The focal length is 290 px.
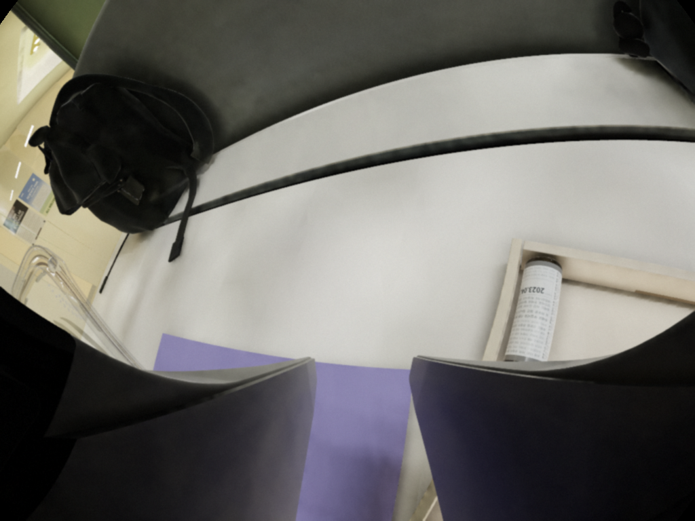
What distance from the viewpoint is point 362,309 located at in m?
0.202

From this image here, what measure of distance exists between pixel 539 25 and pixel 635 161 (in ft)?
0.743

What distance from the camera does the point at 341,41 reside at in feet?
1.032

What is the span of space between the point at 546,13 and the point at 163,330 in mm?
635

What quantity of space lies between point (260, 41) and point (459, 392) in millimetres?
466

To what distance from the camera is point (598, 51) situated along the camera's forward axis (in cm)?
20.3

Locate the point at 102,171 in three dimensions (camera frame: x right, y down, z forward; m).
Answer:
(-0.425, -0.153, 0.358)

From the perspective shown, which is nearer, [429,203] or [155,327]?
[429,203]

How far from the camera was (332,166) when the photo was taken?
30.7 centimetres

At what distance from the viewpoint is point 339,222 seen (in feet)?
0.834

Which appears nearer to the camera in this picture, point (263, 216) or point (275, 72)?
point (263, 216)

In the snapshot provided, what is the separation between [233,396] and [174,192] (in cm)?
60.3

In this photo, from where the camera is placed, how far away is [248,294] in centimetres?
26.9

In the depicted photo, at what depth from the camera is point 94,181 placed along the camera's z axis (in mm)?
380

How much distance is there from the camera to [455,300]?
172mm

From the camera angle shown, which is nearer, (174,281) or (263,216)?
(263,216)

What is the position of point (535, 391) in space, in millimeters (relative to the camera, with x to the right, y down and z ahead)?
(23, 16, 28)
